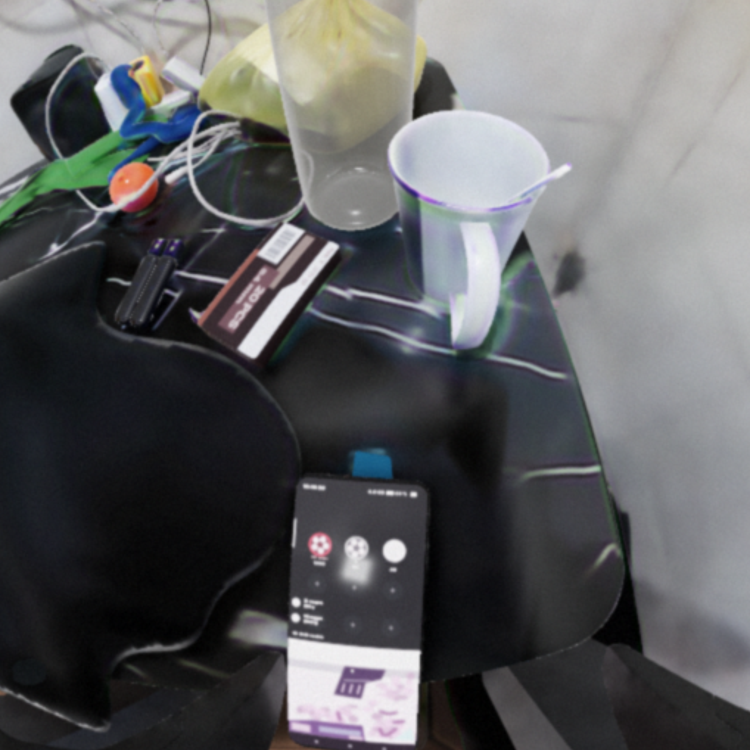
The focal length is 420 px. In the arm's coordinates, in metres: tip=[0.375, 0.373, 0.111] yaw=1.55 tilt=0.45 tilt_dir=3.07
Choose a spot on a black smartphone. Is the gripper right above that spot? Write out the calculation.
Black smartphone: pixel (336, 656)
Spot straight below the gripper: (430, 601)
Gap right in the image ≈ -0.049 m
Gap up in the image ≈ -0.031 m
Image right, in the arm's axes = (cos(yaw), sin(yaw)) = (cos(1.55), sin(1.55)) = (0.021, 1.000)
Image up, in the arm's axes = (-sin(yaw), cos(yaw)) = (-1.000, 0.021)
Move = gap right * image right + gap up * image up = -0.049 * (0.021, 1.000) + (-0.031) * (-1.000, 0.021) = (0.030, -0.050) m
New position = tip + move = (0.375, 0.373) + (0.030, -0.050) = (0.405, 0.323) m
Distance to move = sqrt(0.030^2 + (-0.050)^2) = 0.058 m
Lined up (within 0.02 m)? 0.058 >= 0.02, so no
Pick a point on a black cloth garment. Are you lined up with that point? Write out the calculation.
Black cloth garment: pixel (40, 436)
Spot straight below the gripper: (430, 601)
Gap right in the image ≈ -0.257 m
Gap up in the image ≈ 0.073 m
Image right, in the arm's axes = (cos(yaw), sin(yaw)) = (cos(1.55), sin(1.55)) = (0.021, 1.000)
Image up, in the arm's axes = (-sin(yaw), cos(yaw)) = (-1.000, 0.021)
Move = gap right * image right + gap up * image up = -0.257 * (0.021, 1.000) + 0.073 * (-1.000, 0.021) = (-0.078, -0.255) m
New position = tip + move = (0.375, 0.373) + (-0.078, -0.255) = (0.297, 0.118) m
Distance to move = sqrt((-0.078)^2 + (-0.255)^2) = 0.267 m
Lined up (within 0.02 m)? 0.267 >= 0.02, so no
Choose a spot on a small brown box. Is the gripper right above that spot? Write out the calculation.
Small brown box: pixel (264, 305)
Spot straight below the gripper: (430, 601)
Gap right in the image ≈ -0.103 m
Gap up in the image ≈ 0.169 m
Image right, in the arm's axes = (cos(yaw), sin(yaw)) = (cos(1.55), sin(1.55)) = (0.021, 1.000)
Image up, in the arm's axes = (-sin(yaw), cos(yaw)) = (-1.000, 0.021)
Move = gap right * image right + gap up * image up = -0.103 * (0.021, 1.000) + 0.169 * (-1.000, 0.021) = (-0.171, -0.099) m
New position = tip + move = (0.375, 0.373) + (-0.171, -0.099) = (0.204, 0.274) m
Distance to move = sqrt((-0.171)^2 + (-0.099)^2) = 0.198 m
Lined up (within 0.02 m)? 0.198 >= 0.02, so no
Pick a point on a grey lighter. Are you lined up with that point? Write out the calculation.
Grey lighter: pixel (164, 268)
Spot straight below the gripper: (430, 601)
Gap right in the image ≈ -0.197 m
Gap up in the image ≈ 0.210 m
Image right, in the arm's axes = (cos(yaw), sin(yaw)) = (cos(1.55), sin(1.55)) = (0.021, 1.000)
Image up, in the arm's axes = (-sin(yaw), cos(yaw)) = (-1.000, 0.021)
Move = gap right * image right + gap up * image up = -0.197 * (0.021, 1.000) + 0.210 * (-1.000, 0.021) = (-0.214, -0.193) m
New position = tip + move = (0.375, 0.373) + (-0.214, -0.193) = (0.161, 0.180) m
Distance to move = sqrt((-0.214)^2 + (-0.193)^2) = 0.288 m
Lined up (within 0.02 m)? 0.288 >= 0.02, so no
